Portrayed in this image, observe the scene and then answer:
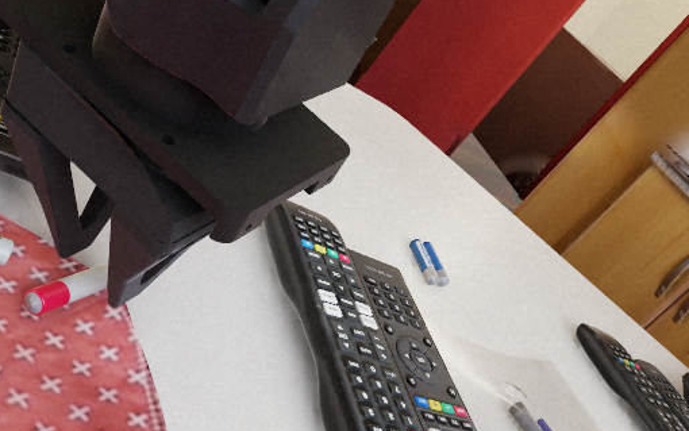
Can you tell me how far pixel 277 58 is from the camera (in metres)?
0.179

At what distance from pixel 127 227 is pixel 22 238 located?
0.111 metres

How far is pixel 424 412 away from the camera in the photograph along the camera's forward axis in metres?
0.357

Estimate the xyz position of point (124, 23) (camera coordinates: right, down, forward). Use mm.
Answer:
(-56, -49, 187)

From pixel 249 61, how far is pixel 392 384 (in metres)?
0.216

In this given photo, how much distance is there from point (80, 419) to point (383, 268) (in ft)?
0.765

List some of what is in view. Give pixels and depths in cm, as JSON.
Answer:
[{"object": "black remote", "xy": [647, 404], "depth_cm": 57.3}]

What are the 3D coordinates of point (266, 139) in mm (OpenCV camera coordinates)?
(-24, -23, 227)

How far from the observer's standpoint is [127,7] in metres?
0.185

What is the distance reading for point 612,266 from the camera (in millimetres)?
1975

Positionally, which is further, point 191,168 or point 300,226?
point 300,226

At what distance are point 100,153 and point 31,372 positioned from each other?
0.309ft

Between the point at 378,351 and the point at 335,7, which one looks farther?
the point at 378,351

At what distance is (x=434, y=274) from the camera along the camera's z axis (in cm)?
53.1

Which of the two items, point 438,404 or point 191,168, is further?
point 438,404

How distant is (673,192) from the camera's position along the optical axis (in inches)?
75.08

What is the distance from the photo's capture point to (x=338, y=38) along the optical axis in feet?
0.651

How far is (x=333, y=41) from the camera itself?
0.197 metres
